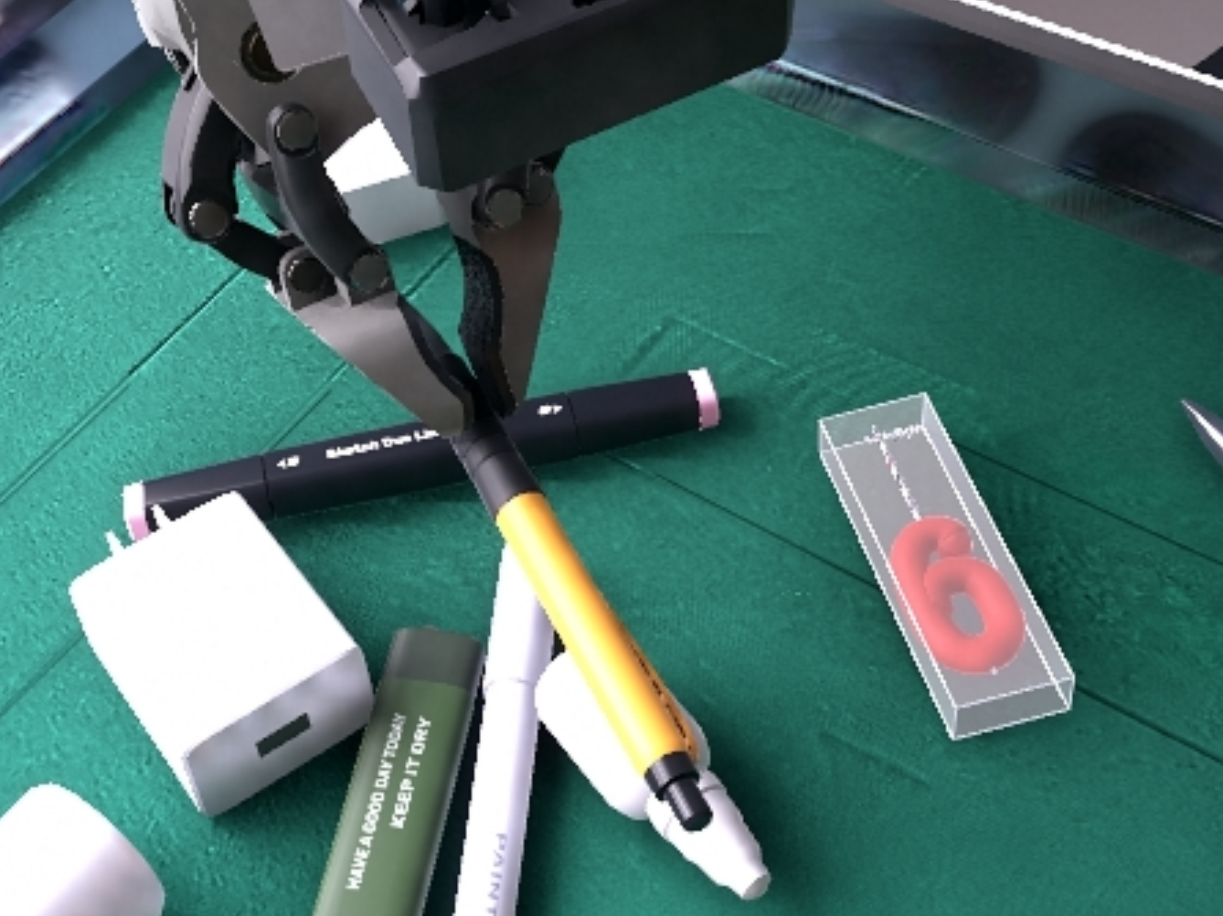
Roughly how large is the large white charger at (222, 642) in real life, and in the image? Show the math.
Real size: about 6.5 cm
Edge pixels: (151, 535), (302, 764)
Apparent size = sqrt((302 - 151)^2 + (764 - 535)^2) = 274 px
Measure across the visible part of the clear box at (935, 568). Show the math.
Real size: about 3.0 cm
Edge pixels: (886, 592), (1003, 537)
Apparent size = sqrt((1003 - 886)^2 + (592 - 537)^2) = 129 px
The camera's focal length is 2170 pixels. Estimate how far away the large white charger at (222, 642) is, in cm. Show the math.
Distance from the camera = focal length * real size / apparent size = 2170 * 6.5 / 274 = 51.5 cm
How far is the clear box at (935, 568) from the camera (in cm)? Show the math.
Distance from the camera = focal length * real size / apparent size = 2170 * 3.0 / 129 = 50.5 cm
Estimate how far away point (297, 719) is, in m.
0.50
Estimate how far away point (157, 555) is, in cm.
51.8
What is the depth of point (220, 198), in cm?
43.8
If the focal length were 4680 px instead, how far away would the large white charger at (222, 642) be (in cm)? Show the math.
Distance from the camera = focal length * real size / apparent size = 4680 * 6.5 / 274 = 111.0 cm
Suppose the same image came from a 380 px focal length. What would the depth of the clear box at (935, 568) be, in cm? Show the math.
Distance from the camera = focal length * real size / apparent size = 380 * 3.0 / 129 = 8.8 cm
